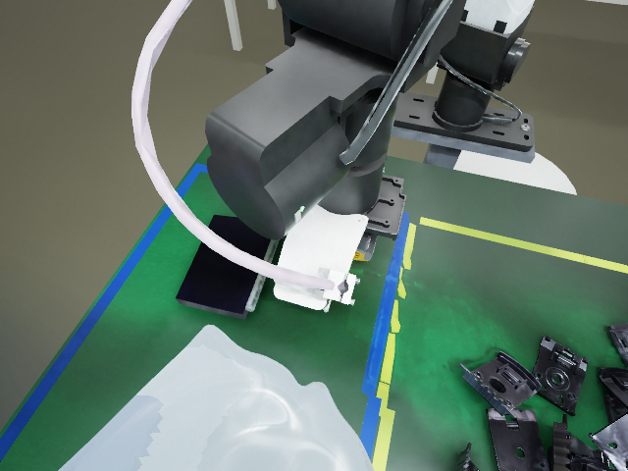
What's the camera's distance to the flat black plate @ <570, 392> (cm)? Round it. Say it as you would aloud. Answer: twenty-nine centimetres
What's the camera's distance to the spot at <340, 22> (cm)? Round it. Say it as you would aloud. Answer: sixteen centimetres
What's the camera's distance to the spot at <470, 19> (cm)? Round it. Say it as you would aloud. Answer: thirty-five centimetres
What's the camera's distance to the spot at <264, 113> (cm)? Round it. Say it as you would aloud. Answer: sixteen centimetres
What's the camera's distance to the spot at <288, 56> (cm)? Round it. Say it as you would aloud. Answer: nineteen centimetres
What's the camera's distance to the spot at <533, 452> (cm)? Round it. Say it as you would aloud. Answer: twenty-seven centimetres
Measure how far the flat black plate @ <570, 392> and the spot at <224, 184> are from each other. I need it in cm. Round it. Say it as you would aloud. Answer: thirty-two centimetres
